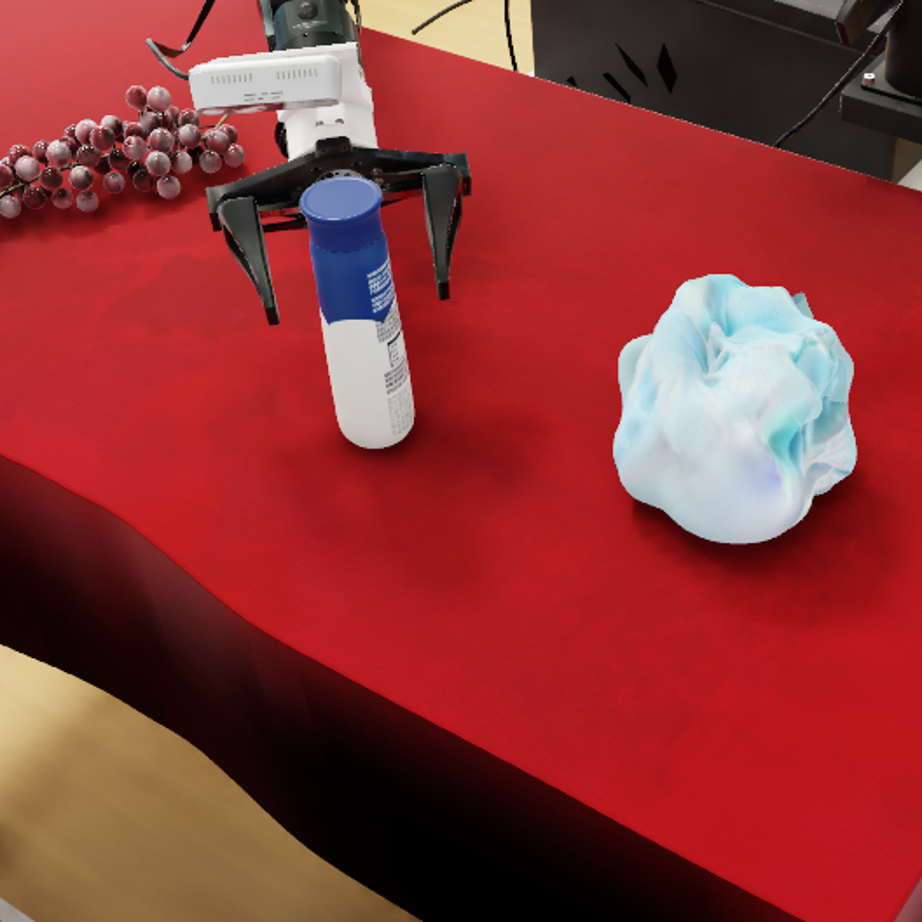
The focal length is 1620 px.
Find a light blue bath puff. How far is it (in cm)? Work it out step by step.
Position in the image: (744, 411)
Edges: (734, 275), (734, 543)
Apparent span = 543 - 275 = 268 px
True span ~ 15.9 cm
Distance from the camera = focal length * true span / apparent span = 1620 * 15.9 / 268 = 96.1 cm
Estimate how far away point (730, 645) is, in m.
0.915
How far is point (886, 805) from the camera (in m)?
0.832
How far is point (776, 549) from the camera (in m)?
0.964
